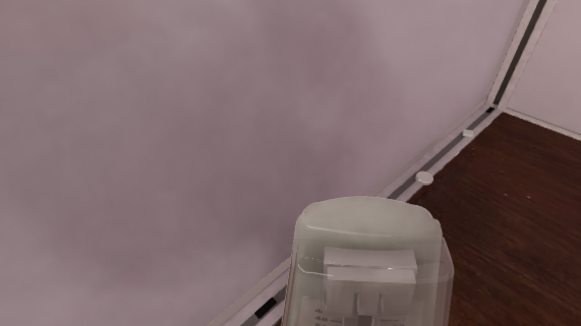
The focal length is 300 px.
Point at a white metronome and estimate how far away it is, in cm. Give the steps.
Position in the image: (344, 209)
Edges: (299, 217), (431, 215)
Size in the image = sqrt((431 - 299)**2 + (217 - 215)**2) = 132 px
True size ~ 4.1 cm
Distance = focal length * true size / size in the image = 300 * 4.1 / 132 = 9.3 cm
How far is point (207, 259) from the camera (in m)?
0.198
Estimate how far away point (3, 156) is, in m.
0.099
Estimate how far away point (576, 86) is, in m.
0.416
